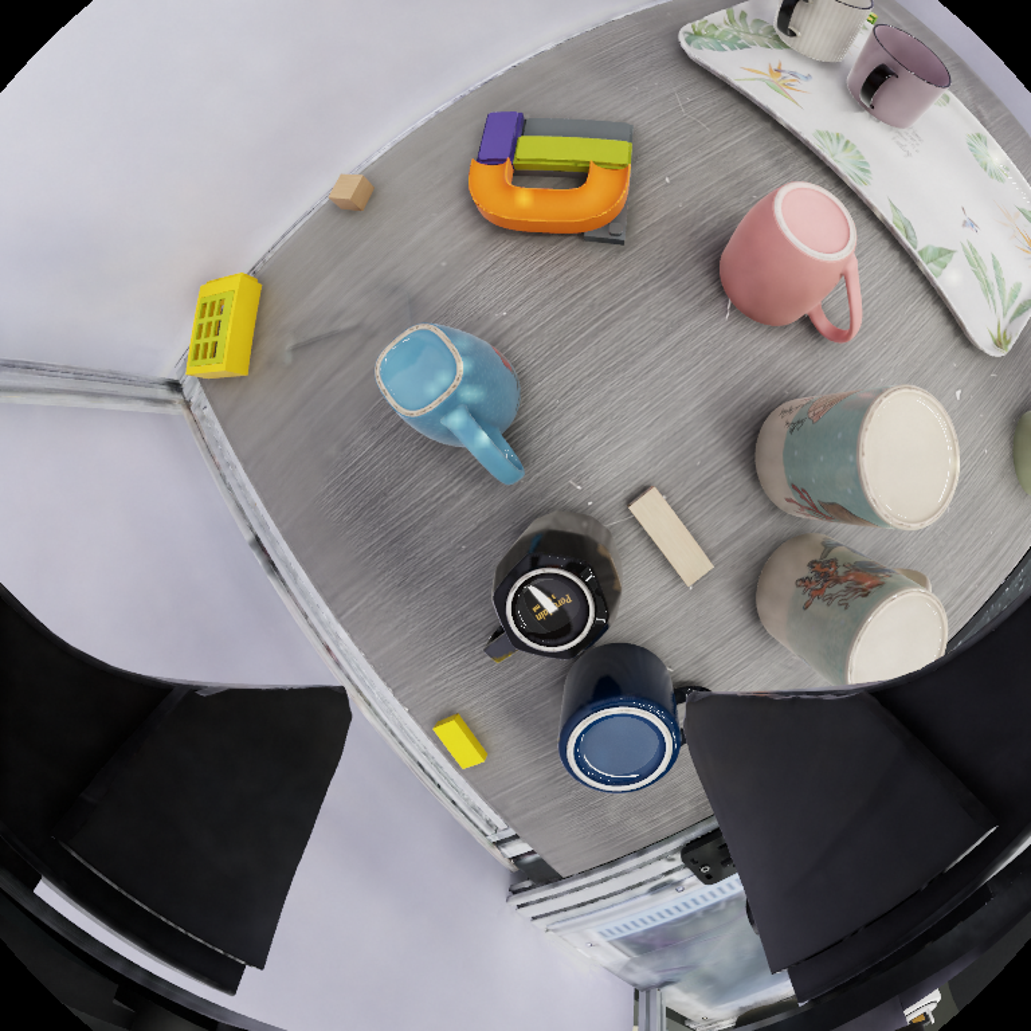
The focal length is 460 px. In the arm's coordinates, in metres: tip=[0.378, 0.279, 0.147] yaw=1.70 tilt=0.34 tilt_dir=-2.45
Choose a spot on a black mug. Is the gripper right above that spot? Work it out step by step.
Black mug: at (567, 599)
Where the gripper would land: (564, 568)
Offset right in the picture ≈ 0.002 m
Offset up in the picture ≈ -0.017 m
Picture right, in the arm's axes = (cos(yaw), sin(yaw)) = (cos(1.70), sin(1.70)) = (-0.129, 0.992)
Picture up, in the arm's axes = (-sin(yaw), cos(yaw)) = (-0.992, -0.129)
Move = offset right * picture right + offset up * picture up = 0.002 * (-0.129, 0.992) + (-0.017) * (-0.992, -0.129) = (0.017, 0.004) m
Goal = tip + move = (0.378, 0.279) + (0.017, 0.004) = (0.395, 0.283) m
Length of the move = sqrt(0.017^2 + 0.004^2) = 0.017 m
Lined up (within 0.02 m)? 0.017 < 0.02, so yes
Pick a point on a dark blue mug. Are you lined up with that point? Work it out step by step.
Dark blue mug: at (622, 756)
Where the gripper would land: (564, 568)
Offset right in the picture ≈ 0.042 m
Offset up in the picture ≈ -0.137 m
Picture right, in the arm's axes = (cos(yaw), sin(yaw)) = (cos(1.70), sin(1.70)) = (-0.129, 0.992)
Picture up, in the arm's axes = (-sin(yaw), cos(yaw)) = (-0.992, -0.129)
Move = offset right * picture right + offset up * picture up = 0.042 * (-0.129, 0.992) + (-0.137) * (-0.992, -0.129) = (0.130, 0.059) m
Goal = tip + move = (0.378, 0.279) + (0.130, 0.059) = (0.508, 0.338) m
Length of the move = sqrt(0.130^2 + 0.059^2) = 0.143 m
Lined up (within 0.02 m)? 0.143 >= 0.02, so no
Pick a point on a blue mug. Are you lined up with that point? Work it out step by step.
Blue mug: at (470, 411)
Where the gripper would land: (564, 568)
Offset right in the picture ≈ -0.059 m
Offset up in the picture ≈ 0.085 m
Picture right, in the arm's axes = (cos(yaw), sin(yaw)) = (cos(1.70), sin(1.70)) = (-0.129, 0.992)
Picture up, in the arm's axes = (-sin(yaw), cos(yaw)) = (-0.992, -0.129)
Move = offset right * picture right + offset up * picture up = -0.059 * (-0.129, 0.992) + 0.085 * (-0.992, -0.129) = (-0.077, -0.069) m
Goal = tip + move = (0.378, 0.279) + (-0.077, -0.069) = (0.301, 0.210) m
Length of the move = sqrt((-0.077)^2 + (-0.069)^2) = 0.103 m
Lined up (within 0.02 m)? 0.103 >= 0.02, so no
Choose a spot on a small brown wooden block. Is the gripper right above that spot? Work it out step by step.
Small brown wooden block: at (359, 191)
Where the gripper would land: (564, 568)
Offset right in the picture ≈ -0.188 m
Offset up in the picture ≈ 0.309 m
Picture right, in the arm's axes = (cos(yaw), sin(yaw)) = (cos(1.70), sin(1.70)) = (-0.129, 0.992)
Picture up, in the arm's axes = (-sin(yaw), cos(yaw)) = (-0.992, -0.129)
Move = offset right * picture right + offset up * picture up = -0.188 * (-0.129, 0.992) + 0.309 * (-0.992, -0.129) = (-0.282, -0.226) m
Goal = tip + move = (0.378, 0.279) + (-0.282, -0.226) = (0.096, 0.053) m
Length of the move = sqrt((-0.282)^2 + (-0.226)^2) = 0.361 m
Lined up (within 0.02 m)? 0.361 >= 0.02, so no
